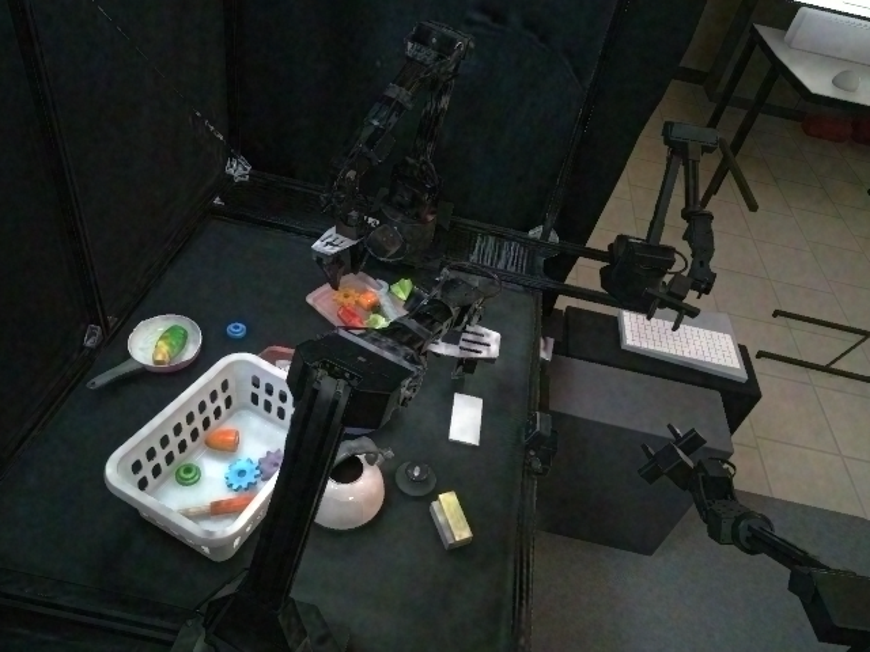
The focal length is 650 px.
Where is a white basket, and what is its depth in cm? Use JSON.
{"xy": [151, 504], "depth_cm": 77.9}
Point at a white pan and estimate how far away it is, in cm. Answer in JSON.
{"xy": [140, 337], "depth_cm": 110.0}
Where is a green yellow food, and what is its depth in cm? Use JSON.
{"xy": [166, 348], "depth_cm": 106.4}
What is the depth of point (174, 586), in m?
0.82
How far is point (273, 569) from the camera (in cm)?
60.5
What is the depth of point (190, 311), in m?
1.18
